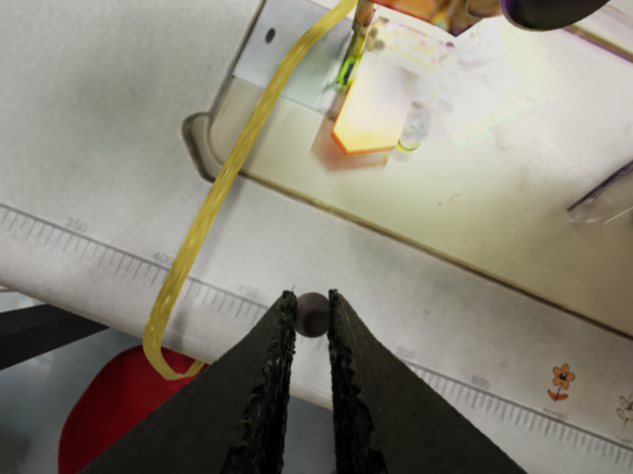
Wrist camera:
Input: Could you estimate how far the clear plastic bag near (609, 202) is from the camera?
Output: Roughly 169 millimetres.
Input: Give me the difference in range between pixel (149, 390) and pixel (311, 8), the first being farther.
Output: Roughly 251 millimetres farther from the camera.
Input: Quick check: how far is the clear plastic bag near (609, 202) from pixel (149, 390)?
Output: Around 588 millimetres.
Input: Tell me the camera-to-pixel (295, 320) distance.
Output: Maybe 98 millimetres.
